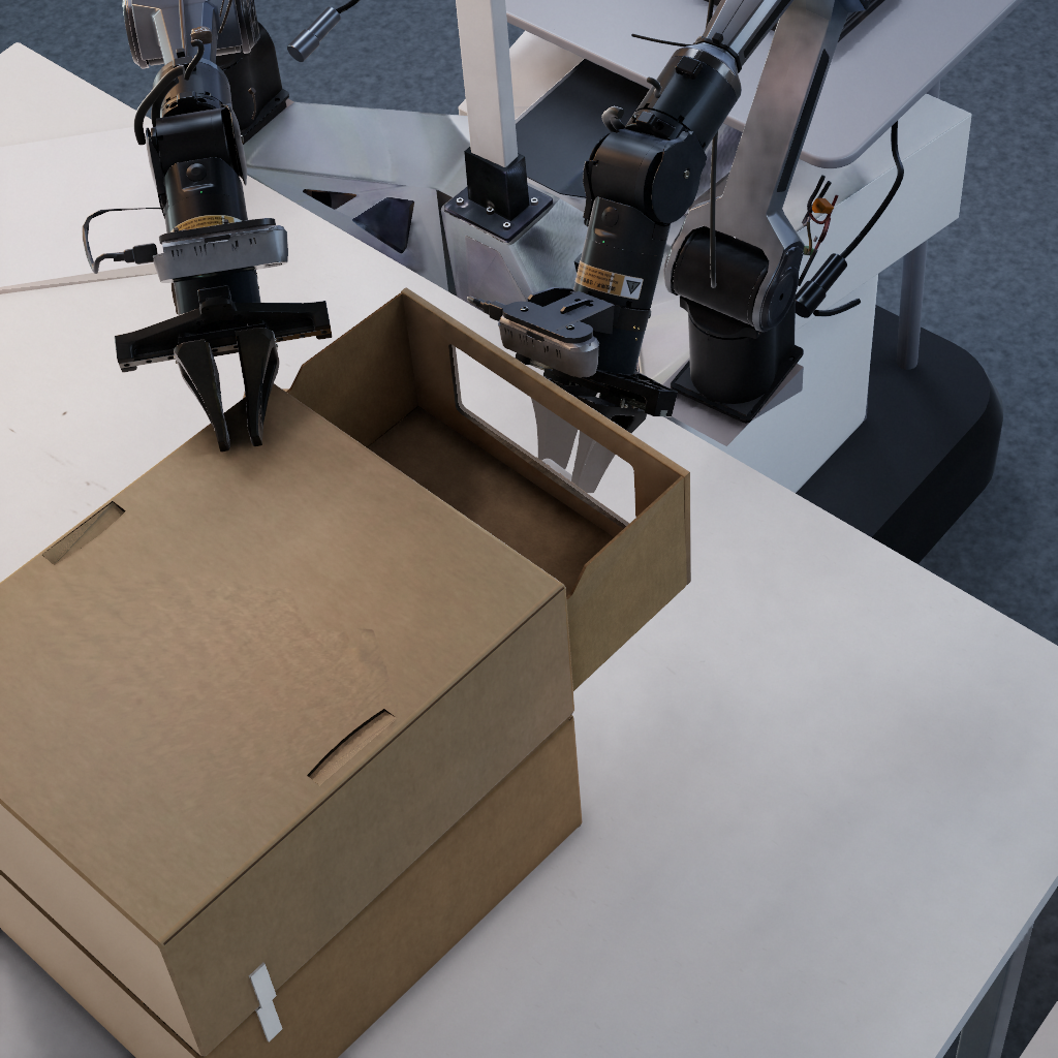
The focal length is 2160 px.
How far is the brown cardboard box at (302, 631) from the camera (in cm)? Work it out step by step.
Physical span: about 49.0 cm
Edge pixels: (27, 894), (559, 387)
Span in pixels = sqrt((559 - 27)^2 + (894 - 387)^2) = 735 px
Distance from the camera = focal length * physical span / span in pixels = 2160 * 49.0 / 735 = 144.0 cm
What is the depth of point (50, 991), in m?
1.510
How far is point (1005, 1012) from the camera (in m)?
1.942
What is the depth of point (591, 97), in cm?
213.0
